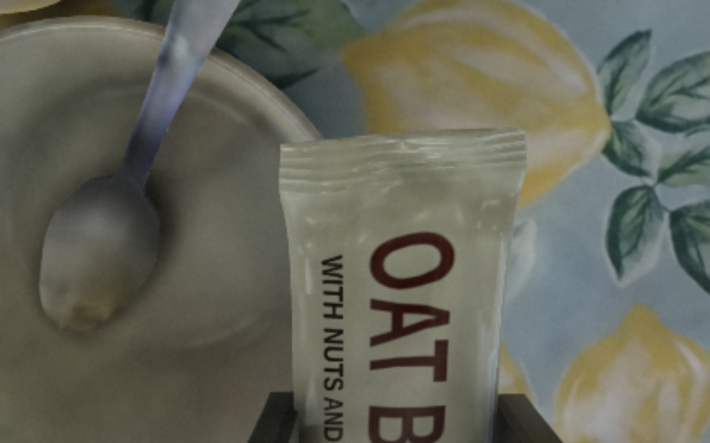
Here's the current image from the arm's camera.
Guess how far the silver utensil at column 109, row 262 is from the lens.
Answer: 0.267m
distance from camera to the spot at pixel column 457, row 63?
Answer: 0.251m
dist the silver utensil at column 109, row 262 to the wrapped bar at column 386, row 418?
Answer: 0.157m
